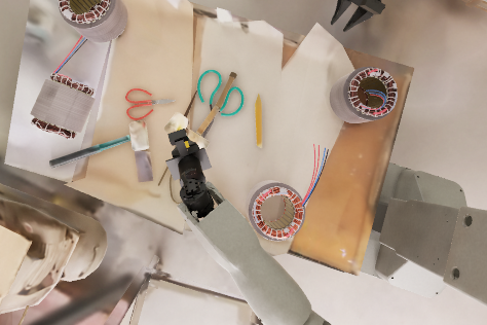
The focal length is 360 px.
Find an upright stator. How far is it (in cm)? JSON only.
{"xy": [348, 83], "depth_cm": 96.9}
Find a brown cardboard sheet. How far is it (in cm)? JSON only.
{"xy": [133, 59], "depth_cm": 112.9}
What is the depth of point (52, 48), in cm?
114.1
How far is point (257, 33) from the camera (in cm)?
113.4
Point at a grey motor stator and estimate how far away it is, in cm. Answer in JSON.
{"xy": [294, 221], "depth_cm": 90.6}
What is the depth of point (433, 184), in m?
1.499
